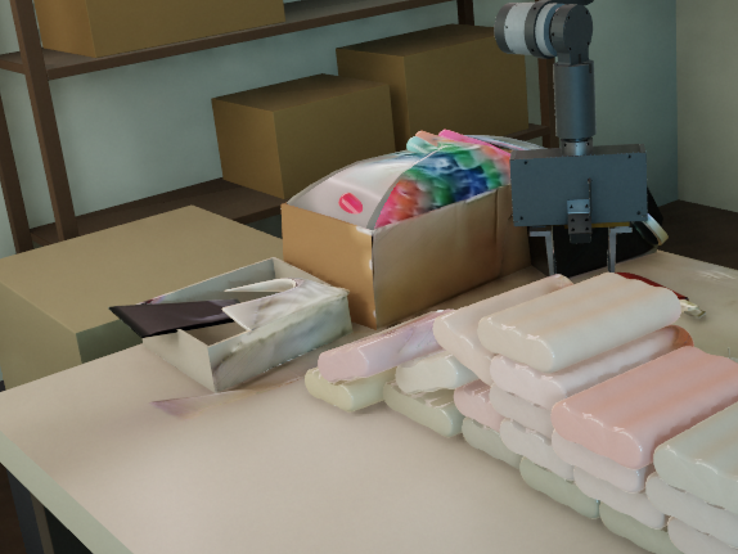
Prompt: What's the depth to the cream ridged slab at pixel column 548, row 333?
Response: 0.98 m

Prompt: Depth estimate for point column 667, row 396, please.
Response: 0.92 m

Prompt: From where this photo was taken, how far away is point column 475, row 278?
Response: 1.53 m

